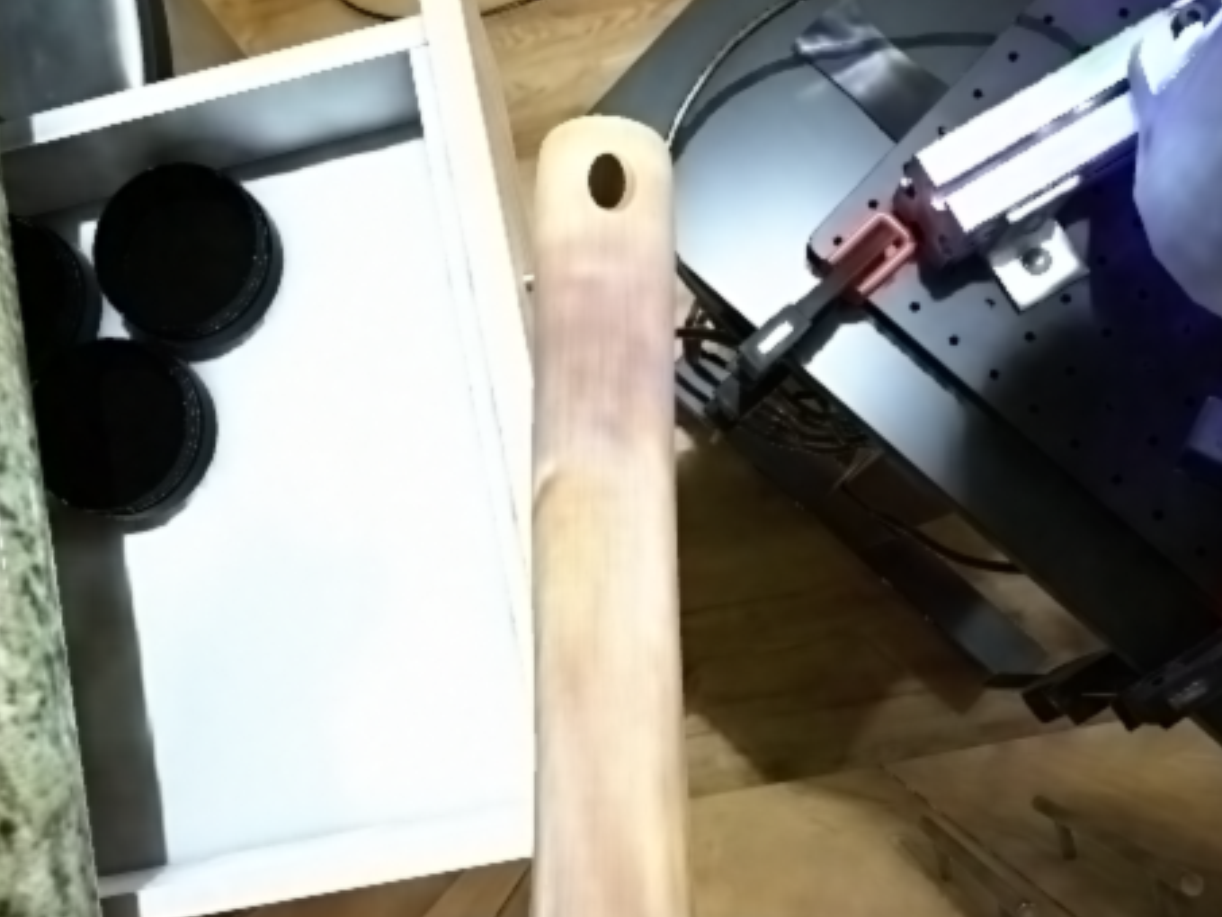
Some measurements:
The black lid located at (182, 230) is roughly 10 centimetres across.
The wooden utensil located at (613, 681) is at a depth of 11 centimetres.
